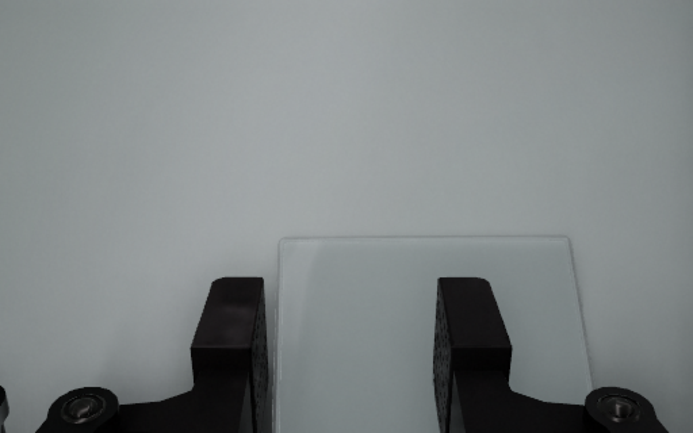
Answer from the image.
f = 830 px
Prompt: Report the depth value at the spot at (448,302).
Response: 0.112 m

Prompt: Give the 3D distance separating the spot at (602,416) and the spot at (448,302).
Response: 0.027 m

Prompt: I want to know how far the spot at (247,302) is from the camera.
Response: 0.112 m

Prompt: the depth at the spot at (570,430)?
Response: 0.095 m

